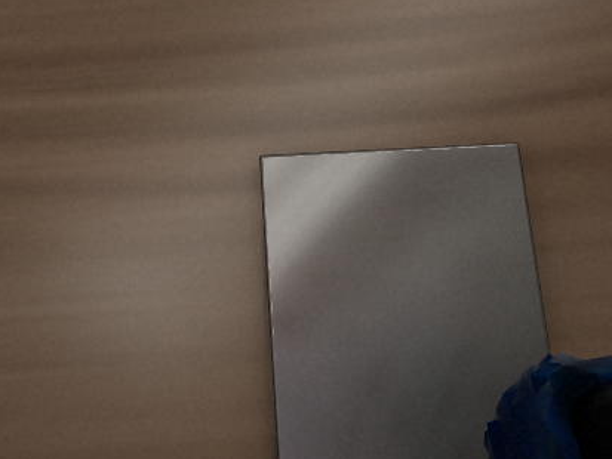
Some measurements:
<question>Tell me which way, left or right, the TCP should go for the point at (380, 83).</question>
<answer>Right.</answer>
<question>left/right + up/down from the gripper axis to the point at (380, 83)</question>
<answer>Right by 3.3 centimeters, down by 1.2 centimeters.</answer>
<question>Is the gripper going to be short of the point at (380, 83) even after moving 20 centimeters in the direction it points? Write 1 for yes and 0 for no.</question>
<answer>0</answer>
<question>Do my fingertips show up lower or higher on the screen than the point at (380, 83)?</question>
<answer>Lower.</answer>
